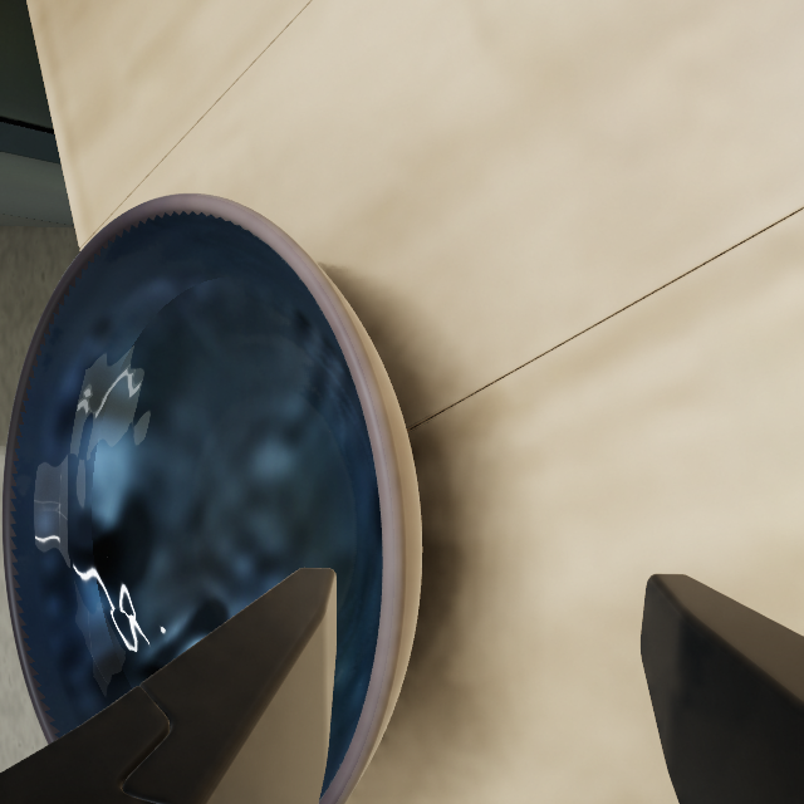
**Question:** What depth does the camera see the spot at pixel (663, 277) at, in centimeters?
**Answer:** approximately 23.2 cm

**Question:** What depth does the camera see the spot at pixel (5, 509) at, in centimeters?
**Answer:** approximately 35.8 cm

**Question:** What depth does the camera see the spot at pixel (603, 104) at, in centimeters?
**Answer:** approximately 24.5 cm

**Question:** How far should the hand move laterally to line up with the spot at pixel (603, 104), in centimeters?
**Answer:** 4.1 cm right

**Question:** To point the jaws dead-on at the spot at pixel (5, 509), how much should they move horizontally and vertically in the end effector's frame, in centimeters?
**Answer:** 16.0 cm left, then 9.0 cm down

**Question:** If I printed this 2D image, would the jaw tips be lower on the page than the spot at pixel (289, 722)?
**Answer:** no

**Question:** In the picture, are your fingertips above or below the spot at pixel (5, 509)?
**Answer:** below

